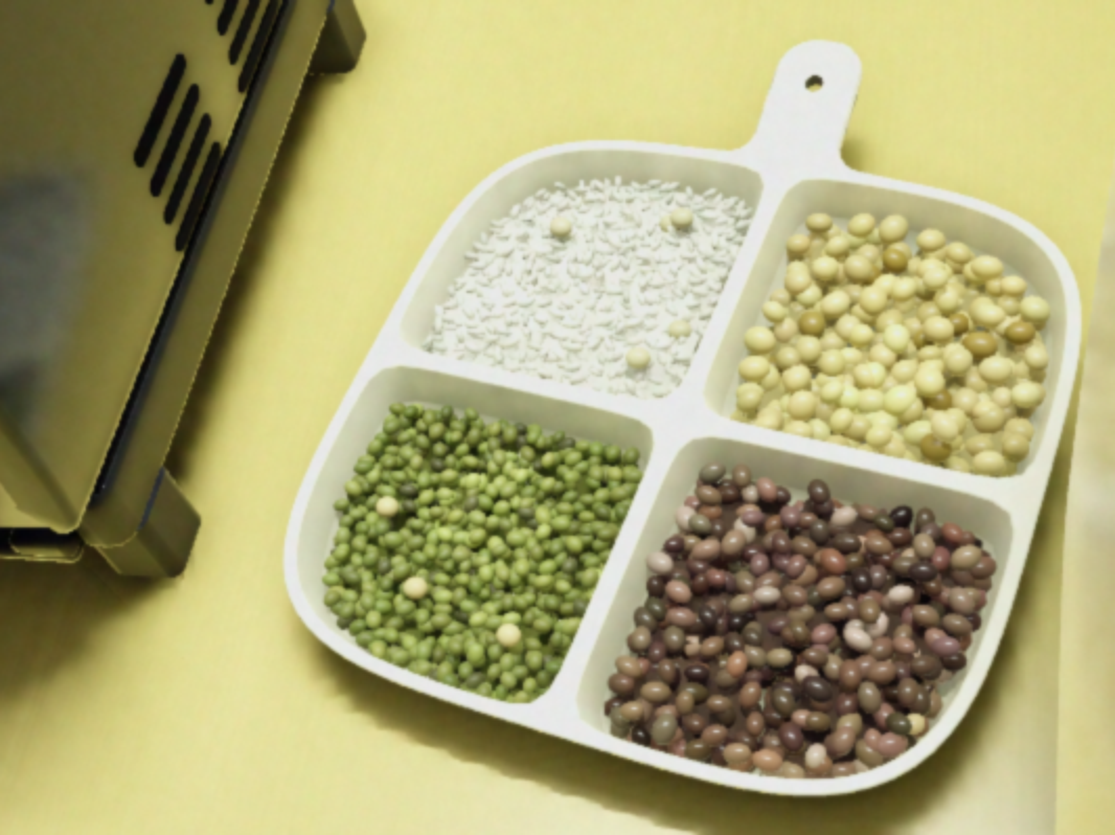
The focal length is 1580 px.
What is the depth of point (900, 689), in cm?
32.0
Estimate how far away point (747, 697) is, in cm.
32.6
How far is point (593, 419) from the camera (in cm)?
37.2
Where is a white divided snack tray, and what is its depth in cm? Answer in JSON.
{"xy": [779, 189], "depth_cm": 39.5}
